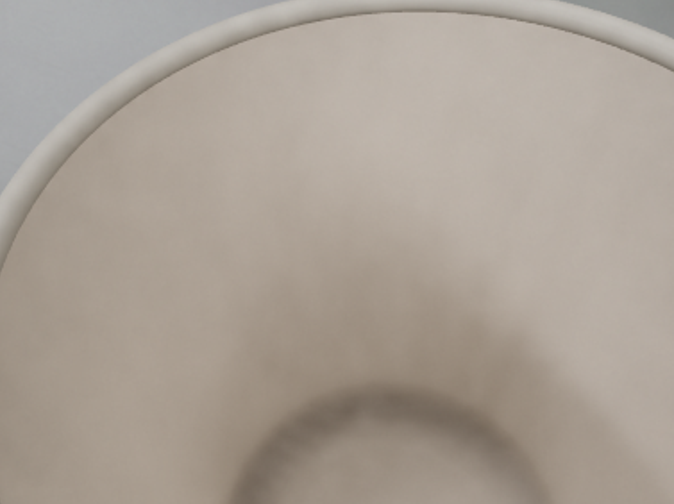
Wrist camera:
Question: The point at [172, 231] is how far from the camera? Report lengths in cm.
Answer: 9.8cm

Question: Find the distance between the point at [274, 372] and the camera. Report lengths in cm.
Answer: 13.5cm

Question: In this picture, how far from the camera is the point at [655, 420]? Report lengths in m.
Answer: 0.103m

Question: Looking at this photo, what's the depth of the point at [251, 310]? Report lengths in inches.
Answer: 4.7in

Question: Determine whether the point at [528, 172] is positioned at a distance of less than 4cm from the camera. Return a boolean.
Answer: false

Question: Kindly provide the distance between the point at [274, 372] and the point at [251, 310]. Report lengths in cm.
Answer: 2.0cm

